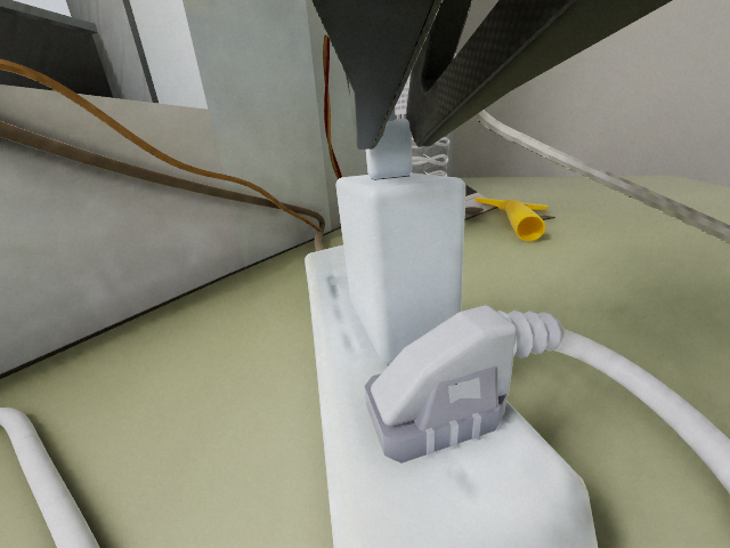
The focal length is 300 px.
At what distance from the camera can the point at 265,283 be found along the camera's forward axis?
0.25 m

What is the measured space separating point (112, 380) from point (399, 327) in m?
0.15

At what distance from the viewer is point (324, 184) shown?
406mm

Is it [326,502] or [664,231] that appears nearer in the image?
[326,502]

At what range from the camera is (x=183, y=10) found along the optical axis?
0.747 feet

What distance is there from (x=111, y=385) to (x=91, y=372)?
0.02 m

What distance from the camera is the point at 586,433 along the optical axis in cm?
10.1

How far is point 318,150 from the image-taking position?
1.268 feet

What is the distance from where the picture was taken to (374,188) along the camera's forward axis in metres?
0.08

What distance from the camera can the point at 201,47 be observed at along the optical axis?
0.789 feet

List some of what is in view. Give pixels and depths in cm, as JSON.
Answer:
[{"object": "white charger", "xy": [424, 274], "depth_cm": 8.7}, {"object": "brown cable", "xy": [143, 172], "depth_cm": 19.5}]

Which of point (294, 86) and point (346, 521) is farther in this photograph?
point (294, 86)

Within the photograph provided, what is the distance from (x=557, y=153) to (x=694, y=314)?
5.82 inches

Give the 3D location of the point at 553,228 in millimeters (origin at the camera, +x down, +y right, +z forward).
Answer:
(-54, 230, 348)

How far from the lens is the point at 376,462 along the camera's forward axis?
0.07 m

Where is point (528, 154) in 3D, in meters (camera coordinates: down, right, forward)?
(-0.419, 0.580, 1.015)

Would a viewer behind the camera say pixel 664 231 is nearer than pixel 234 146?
No
